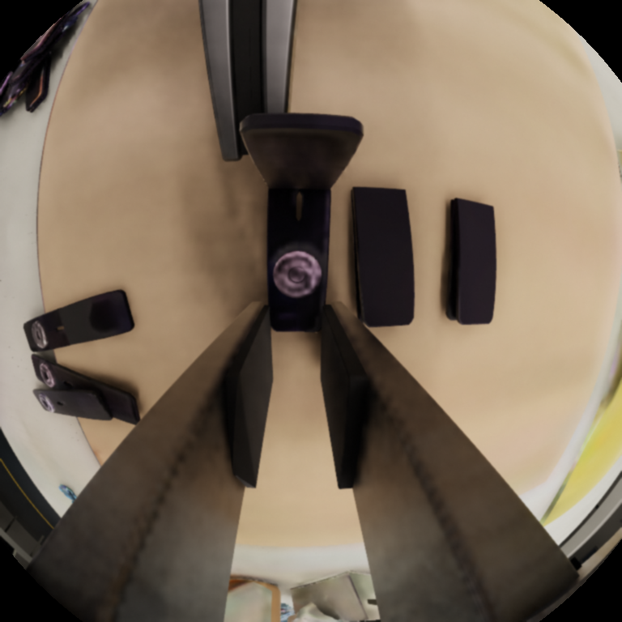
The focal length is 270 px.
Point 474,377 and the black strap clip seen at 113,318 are 6.5 in apart.
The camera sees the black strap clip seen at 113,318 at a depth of 3.5 in.
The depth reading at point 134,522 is 0.5 in.
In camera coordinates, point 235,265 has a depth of 3.6 in.
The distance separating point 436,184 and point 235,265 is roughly 3.2 in.
